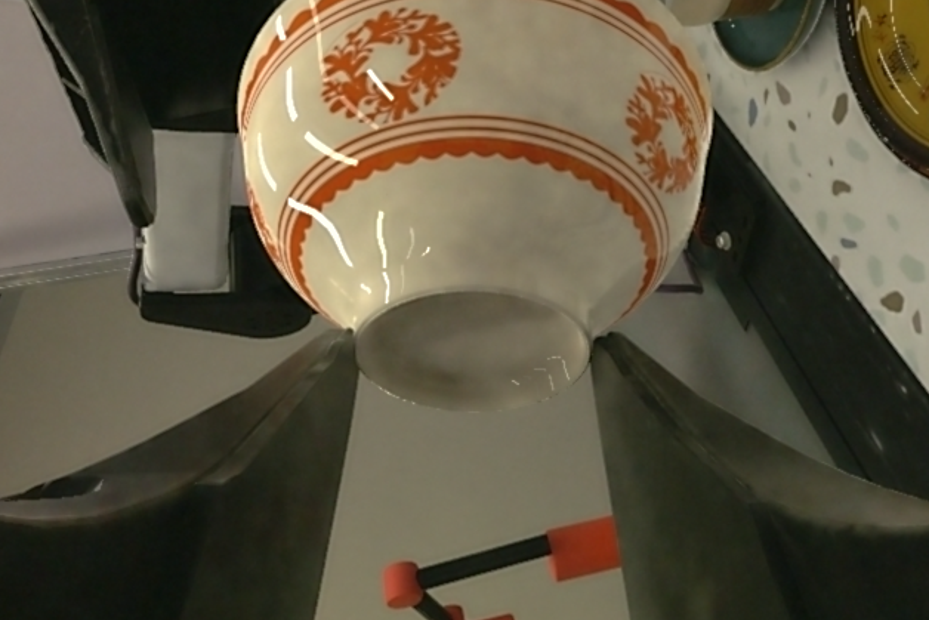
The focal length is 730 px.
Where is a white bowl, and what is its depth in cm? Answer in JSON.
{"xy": [533, 157], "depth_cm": 13.1}
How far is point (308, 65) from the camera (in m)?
0.14
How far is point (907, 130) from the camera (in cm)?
34.6
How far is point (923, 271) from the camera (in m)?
0.38
